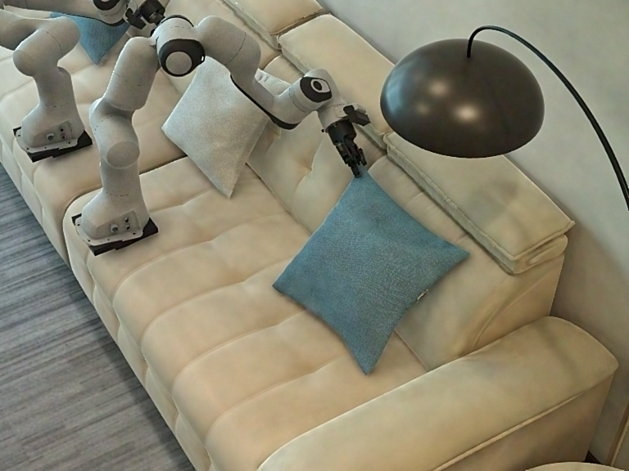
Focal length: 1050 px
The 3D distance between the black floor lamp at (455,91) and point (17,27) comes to 1.60 metres.
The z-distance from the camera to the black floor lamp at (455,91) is 2.28 metres.
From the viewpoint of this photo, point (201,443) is 2.81 metres away.
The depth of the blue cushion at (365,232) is 2.83 metres.
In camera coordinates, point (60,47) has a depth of 3.23 metres.
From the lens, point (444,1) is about 2.89 metres away.
